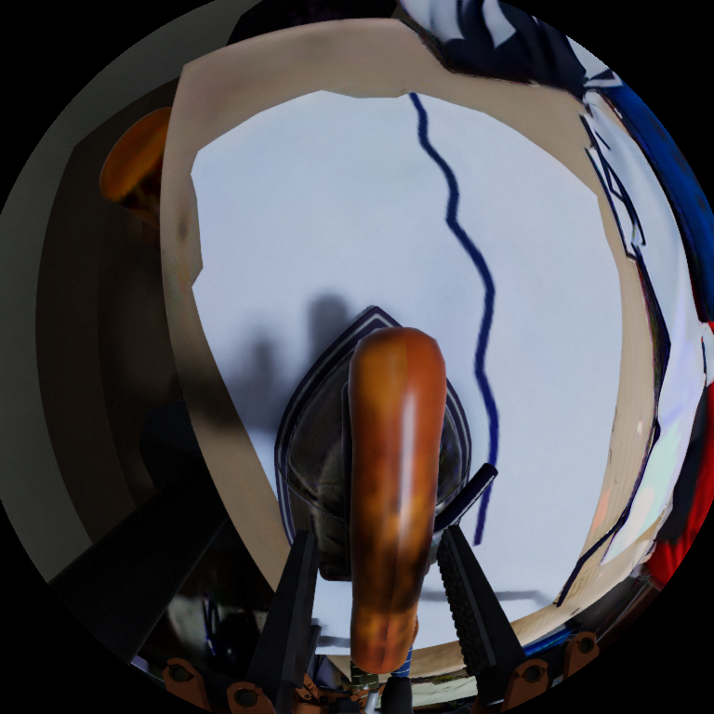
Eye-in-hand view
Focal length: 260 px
From where the picture was taken, the steam iron at (379, 431) is about 7.0 cm away.
The distance between the lens and point (361, 223) is 17.5 cm.
From the look of it, point (521, 273) is 17.5 cm from the camera.
The real-world distance between point (361, 223) and the steam iron at (379, 431) is approximately 15.7 cm.
Point (396, 387) appears at a camera distance of 6.8 cm.
A string stretched from point (387, 251) to point (396, 387) would measure 13.7 cm.
Between point (202, 542) and point (282, 494), the one closer to the camera is point (282, 494).
Straight-line distance, point (455, 442) to point (202, 542): 49.7 cm.
